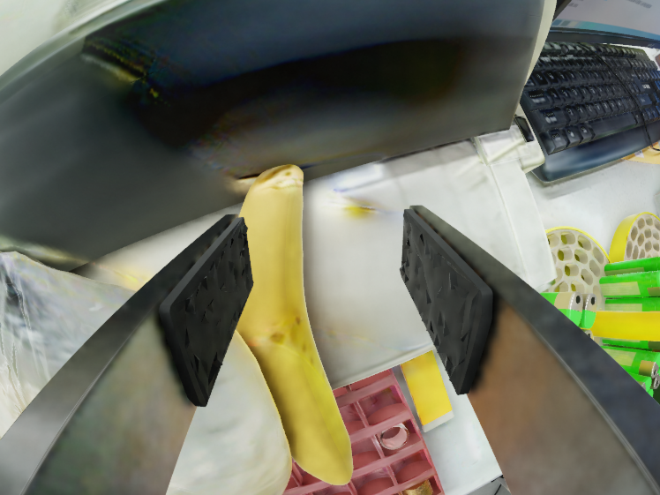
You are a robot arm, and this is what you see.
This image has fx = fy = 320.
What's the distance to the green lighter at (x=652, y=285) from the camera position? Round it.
15 cm

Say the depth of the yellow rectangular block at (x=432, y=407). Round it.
20 cm

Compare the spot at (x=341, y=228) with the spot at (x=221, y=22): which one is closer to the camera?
The spot at (x=221, y=22)

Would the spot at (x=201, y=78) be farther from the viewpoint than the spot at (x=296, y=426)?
No

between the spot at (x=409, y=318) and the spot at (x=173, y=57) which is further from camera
The spot at (x=409, y=318)

